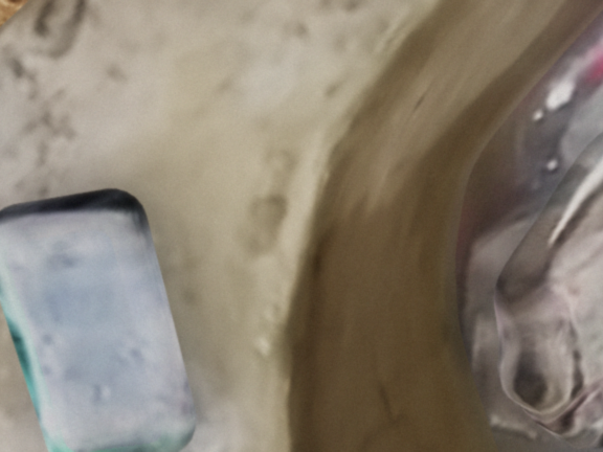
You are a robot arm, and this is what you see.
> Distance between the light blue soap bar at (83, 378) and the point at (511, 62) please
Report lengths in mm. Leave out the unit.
128
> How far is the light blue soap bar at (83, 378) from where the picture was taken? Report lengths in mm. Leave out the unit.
173
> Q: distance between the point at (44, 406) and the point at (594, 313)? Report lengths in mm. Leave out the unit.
153
